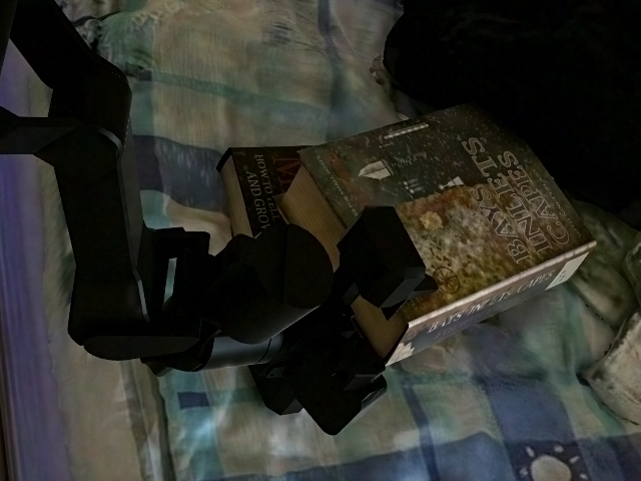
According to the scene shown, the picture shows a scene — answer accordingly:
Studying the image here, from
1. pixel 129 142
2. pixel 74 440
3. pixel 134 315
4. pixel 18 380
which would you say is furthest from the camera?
pixel 18 380

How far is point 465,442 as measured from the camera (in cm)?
95.8

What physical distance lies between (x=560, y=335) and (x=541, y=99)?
20.9 centimetres

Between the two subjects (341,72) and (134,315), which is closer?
(134,315)

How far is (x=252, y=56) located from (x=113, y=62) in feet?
0.442

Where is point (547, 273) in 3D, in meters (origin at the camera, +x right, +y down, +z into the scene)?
(0.187, 0.027, 0.986)

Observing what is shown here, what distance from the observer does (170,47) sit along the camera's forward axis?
1032 mm

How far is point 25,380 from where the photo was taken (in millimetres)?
942

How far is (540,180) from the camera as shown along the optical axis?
1026 mm

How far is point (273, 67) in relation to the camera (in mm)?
1071

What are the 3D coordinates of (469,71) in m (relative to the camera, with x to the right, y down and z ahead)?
(0.125, -0.142, 1.006)

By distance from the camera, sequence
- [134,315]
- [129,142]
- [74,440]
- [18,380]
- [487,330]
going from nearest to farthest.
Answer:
[129,142] < [134,315] < [74,440] < [18,380] < [487,330]

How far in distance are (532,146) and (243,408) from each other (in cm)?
36.2

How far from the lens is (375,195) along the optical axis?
913 millimetres

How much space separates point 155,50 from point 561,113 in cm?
35.6

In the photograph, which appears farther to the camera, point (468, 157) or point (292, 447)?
point (468, 157)

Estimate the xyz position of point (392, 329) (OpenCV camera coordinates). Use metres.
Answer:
(0.053, 0.065, 0.880)

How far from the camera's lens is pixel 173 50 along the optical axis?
3.391 feet

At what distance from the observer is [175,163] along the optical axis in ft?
3.223

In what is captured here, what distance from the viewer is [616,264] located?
43.56 inches

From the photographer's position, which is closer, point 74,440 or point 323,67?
point 74,440

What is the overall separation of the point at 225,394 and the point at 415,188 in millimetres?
217

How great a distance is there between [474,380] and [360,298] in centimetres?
16.0
